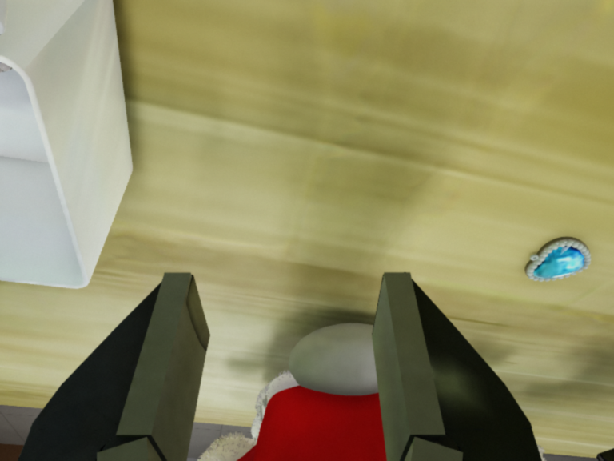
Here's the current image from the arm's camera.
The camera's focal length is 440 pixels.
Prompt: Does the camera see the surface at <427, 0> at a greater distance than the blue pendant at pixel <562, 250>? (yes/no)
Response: No.

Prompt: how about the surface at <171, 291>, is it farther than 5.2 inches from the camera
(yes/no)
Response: No.

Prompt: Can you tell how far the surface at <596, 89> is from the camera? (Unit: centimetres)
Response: 16.5 centimetres.

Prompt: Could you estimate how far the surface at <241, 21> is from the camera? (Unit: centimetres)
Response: 14.8 centimetres.

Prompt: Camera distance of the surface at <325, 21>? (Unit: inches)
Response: 5.8 inches.

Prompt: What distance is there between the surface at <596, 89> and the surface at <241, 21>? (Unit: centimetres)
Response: 13.2 centimetres.

